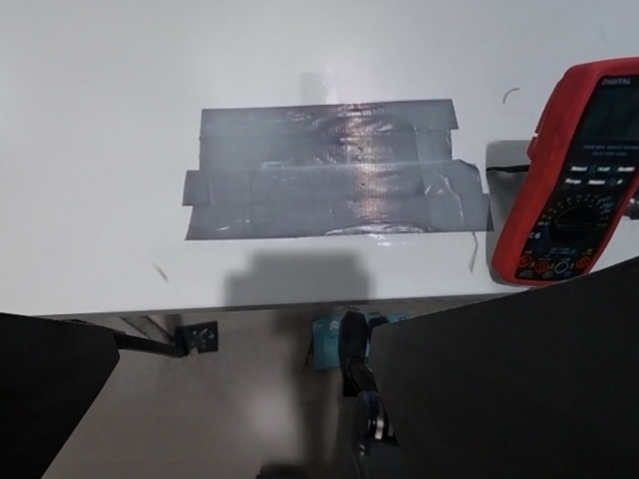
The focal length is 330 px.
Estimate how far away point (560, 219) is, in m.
0.272
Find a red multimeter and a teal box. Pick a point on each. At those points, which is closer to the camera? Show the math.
Red multimeter: at (616, 100), depth ≈ 22.8 cm
Teal box: at (328, 336), depth ≈ 103.0 cm
Comparison: 22.8 < 103.0
Answer: red multimeter
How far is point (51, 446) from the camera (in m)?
0.069
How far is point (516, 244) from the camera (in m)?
0.288
